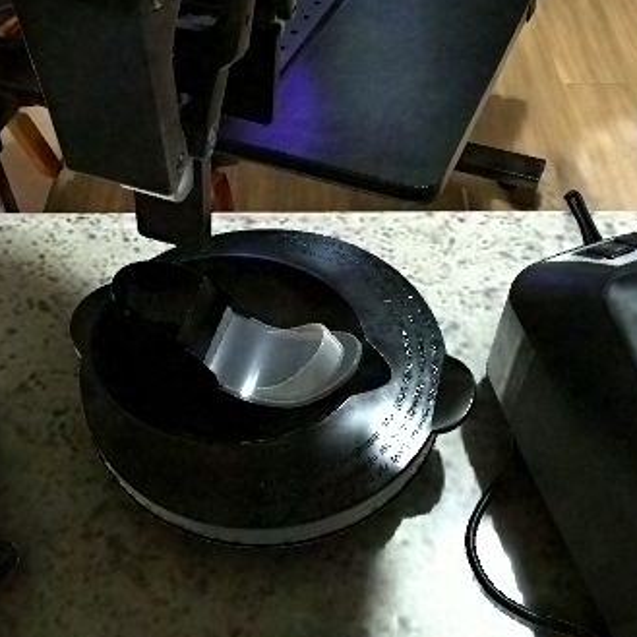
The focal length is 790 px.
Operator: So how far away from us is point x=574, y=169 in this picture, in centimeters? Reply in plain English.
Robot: Measured from the camera, point x=574, y=169 is 169.9 centimeters away.
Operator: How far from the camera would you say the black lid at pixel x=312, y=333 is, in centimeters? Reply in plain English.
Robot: Seen from the camera, the black lid at pixel x=312, y=333 lies at a depth of 33.3 centimeters.
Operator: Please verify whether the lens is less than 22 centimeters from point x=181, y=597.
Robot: No
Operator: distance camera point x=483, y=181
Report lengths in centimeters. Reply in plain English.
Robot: Point x=483, y=181 appears at a camera distance of 167.6 centimeters.
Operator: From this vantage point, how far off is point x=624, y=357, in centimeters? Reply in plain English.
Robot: The distance between the camera and point x=624, y=357 comes out to 25.9 centimeters.
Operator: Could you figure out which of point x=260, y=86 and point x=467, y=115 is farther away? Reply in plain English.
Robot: Comparing point x=260, y=86 with point x=467, y=115, the object at greater depth is point x=467, y=115.
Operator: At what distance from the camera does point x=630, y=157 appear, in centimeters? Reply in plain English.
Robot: The depth of point x=630, y=157 is 172.3 centimeters.
